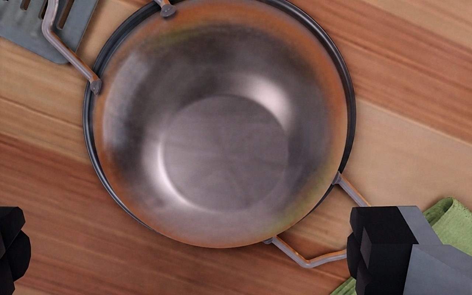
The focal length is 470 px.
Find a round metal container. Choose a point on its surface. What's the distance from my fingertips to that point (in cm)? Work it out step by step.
Where the fingertips would meet: at (188, 226), depth ≈ 11.6 cm
Round metal container: at (224, 96), depth ≈ 13.7 cm
Forward = object depth − fingertip depth = 13.7 − 11.6 = 2.1 cm
Right of the fingertips ≈ 0.8 cm
Down from the fingertips ≈ -3.4 cm
Distance = √(forward² + right² + down²) = √(2.1² + 0.8² + (-3.4)²) = 4.1 cm
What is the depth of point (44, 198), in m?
0.179
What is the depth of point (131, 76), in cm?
14.2
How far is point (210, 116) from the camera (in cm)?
13.9
